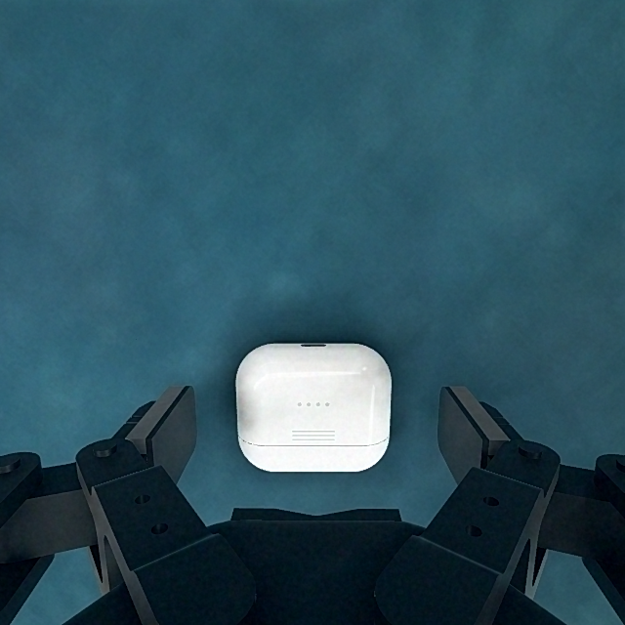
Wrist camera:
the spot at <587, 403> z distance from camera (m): 0.170
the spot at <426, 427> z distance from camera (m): 0.172
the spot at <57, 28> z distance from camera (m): 0.142
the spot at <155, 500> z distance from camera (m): 0.077
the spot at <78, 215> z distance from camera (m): 0.155
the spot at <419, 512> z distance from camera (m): 0.180
